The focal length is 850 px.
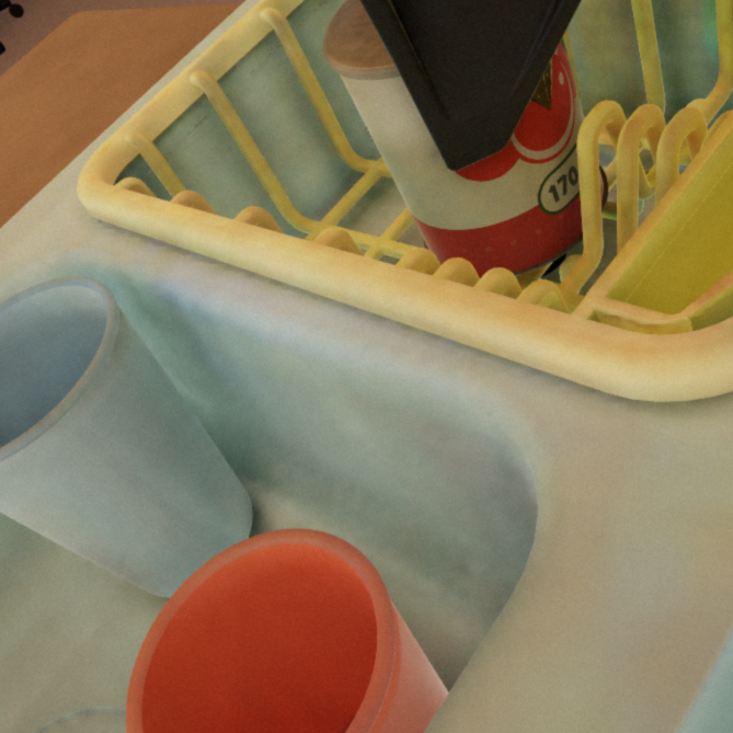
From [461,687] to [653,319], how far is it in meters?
0.053

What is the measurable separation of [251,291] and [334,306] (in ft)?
0.073

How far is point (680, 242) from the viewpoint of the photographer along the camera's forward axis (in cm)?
13.3

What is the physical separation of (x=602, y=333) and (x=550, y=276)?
10.4 centimetres

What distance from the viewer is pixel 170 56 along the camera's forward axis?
637 millimetres

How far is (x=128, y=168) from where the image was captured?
0.230 meters

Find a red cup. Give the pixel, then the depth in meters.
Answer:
(238, 696), 0.140 meters

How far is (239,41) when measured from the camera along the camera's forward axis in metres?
0.241

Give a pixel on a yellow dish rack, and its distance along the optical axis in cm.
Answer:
(697,316), 11.1 cm

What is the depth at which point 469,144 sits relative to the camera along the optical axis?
0.545 ft

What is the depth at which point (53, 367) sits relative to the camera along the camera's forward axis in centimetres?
19.6

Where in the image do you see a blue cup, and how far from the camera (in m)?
(47, 400), 0.198 m

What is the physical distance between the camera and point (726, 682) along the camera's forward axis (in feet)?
0.302

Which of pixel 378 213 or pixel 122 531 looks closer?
pixel 122 531

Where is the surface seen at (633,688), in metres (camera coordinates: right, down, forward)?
(0.028, 0.034, 0.090)

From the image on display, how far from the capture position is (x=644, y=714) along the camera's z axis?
0.287ft

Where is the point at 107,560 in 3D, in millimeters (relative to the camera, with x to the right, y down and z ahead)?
(-56, 42, 183)

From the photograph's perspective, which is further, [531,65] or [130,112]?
[130,112]

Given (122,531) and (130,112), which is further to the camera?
(130,112)

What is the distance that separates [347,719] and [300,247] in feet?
0.293
